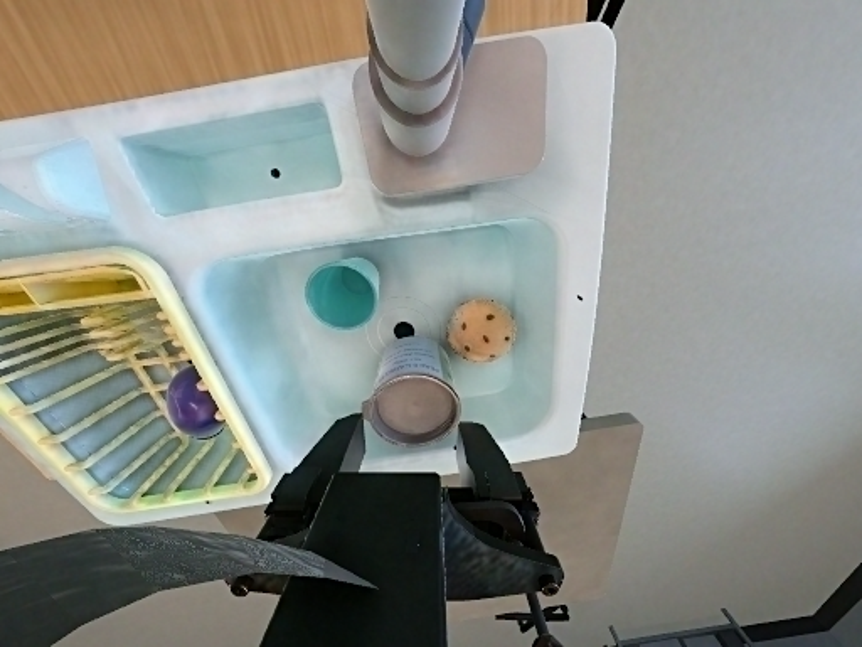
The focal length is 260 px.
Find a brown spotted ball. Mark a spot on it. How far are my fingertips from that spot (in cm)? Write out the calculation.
Where the fingertips would meet: at (410, 433), depth ≈ 14.1 cm
Brown spotted ball: at (470, 339), depth ≈ 19.6 cm
Forward = object depth - fingertip depth = 19.6 - 14.1 = 5.5 cm
Right of the fingertips ≈ 4.1 cm
Down from the fingertips ≈ -4.7 cm
Straight-line distance = √(forward² + right² + down²) = √(5.5² + 4.1² + (-4.7)²) = 8.3 cm
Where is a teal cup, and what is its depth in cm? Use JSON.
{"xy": [347, 287], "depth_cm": 20.4}
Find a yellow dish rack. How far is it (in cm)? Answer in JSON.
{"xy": [39, 294], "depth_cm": 13.5}
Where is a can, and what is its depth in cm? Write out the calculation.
Pixel: (394, 361)
Edges: (379, 364), (449, 362)
Apparent size = √((449 - 379)² + (364 - 362)²) = 70 px
Real size ≈ 5.4 cm
Depth = focal length · real size / apparent size = 260 · 5.4 / 70 = 20.1 cm
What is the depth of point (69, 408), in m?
0.182
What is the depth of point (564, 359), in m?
0.176
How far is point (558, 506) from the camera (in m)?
0.402
